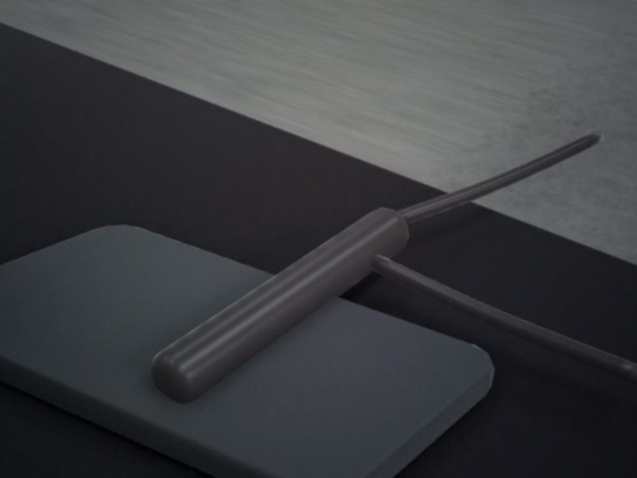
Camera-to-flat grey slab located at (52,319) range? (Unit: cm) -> 14.8 cm
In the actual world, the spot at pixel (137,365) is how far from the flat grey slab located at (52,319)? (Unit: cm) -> 2.1 cm
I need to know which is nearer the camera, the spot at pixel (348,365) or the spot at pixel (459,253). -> the spot at pixel (348,365)
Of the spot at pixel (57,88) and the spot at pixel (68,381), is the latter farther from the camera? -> no
